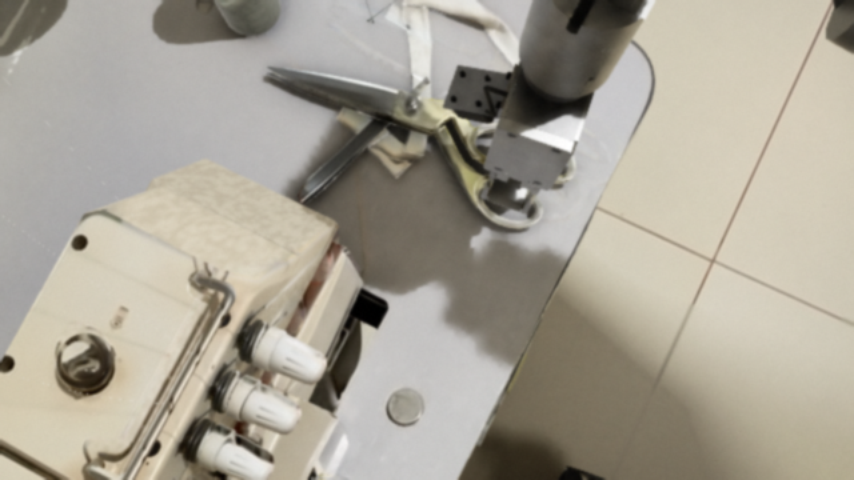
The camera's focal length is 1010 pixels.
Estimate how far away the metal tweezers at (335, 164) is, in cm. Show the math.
Actual size ≈ 8.4 cm
Edges: (300, 200), (380, 120)
Size in pixels = √((380 - 300)² + (200 - 120)²) = 113 px
Distance from the camera = focal length × actual size / size in pixels = 1010 × 8.4 / 113 = 75.1 cm
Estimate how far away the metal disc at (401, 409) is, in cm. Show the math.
Actual size ≈ 2.6 cm
Edges: (391, 420), (418, 393)
Size in pixels = √((418 - 391)² + (420 - 393)²) = 38 px
Distance from the camera = focal length × actual size / size in pixels = 1010 × 2.6 / 38 = 69.1 cm
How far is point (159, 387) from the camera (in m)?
0.510
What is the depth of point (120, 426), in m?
0.506
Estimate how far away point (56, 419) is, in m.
0.509
